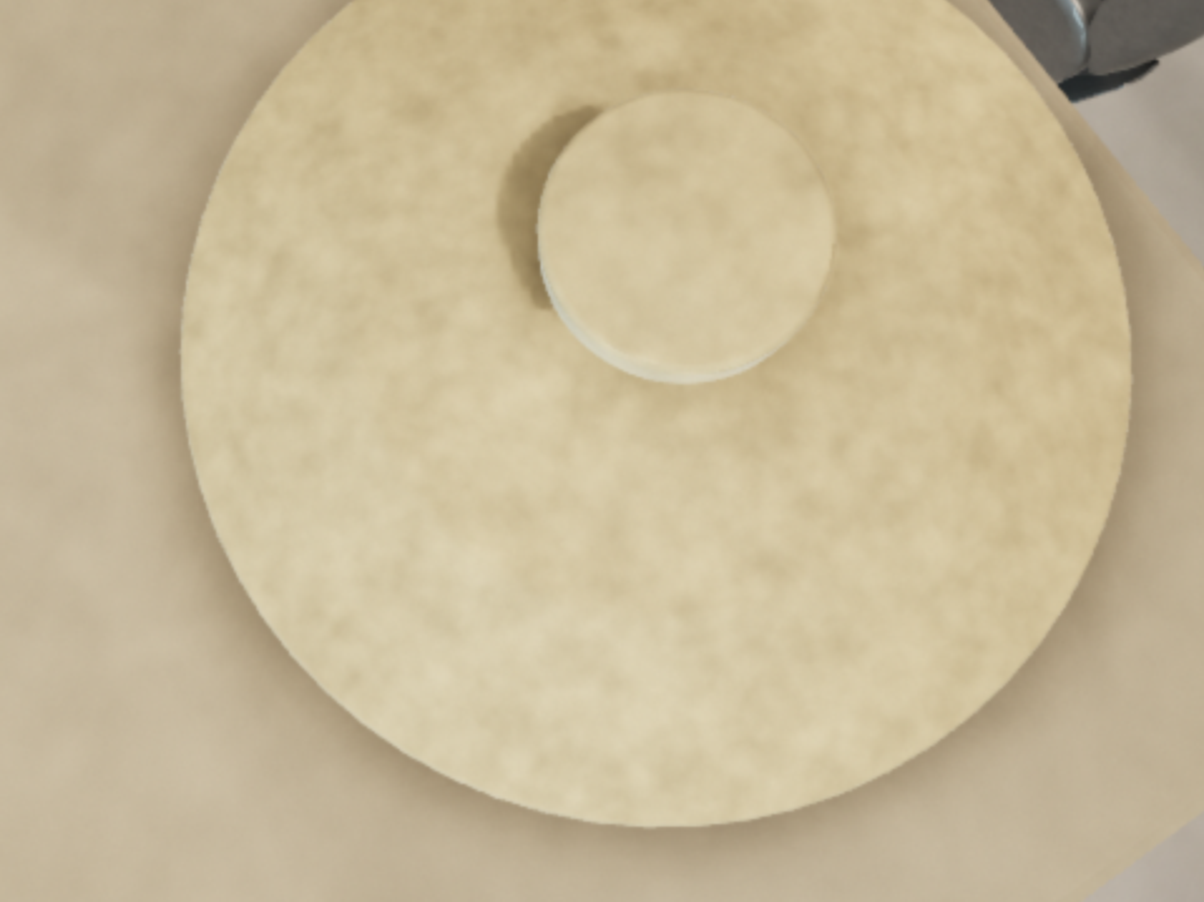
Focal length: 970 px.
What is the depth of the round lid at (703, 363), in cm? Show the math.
Actual span ≈ 13.1 cm
Endpoints: (181, 363), (1131, 363)
Span in pixels = 1131 − 181 = 950 px
Distance = focal length × actual span ÷ span in pixels = 970 × 13.1 ÷ 950 = 13.4 cm
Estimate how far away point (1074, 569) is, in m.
0.129
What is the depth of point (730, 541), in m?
0.121
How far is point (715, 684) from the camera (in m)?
0.122
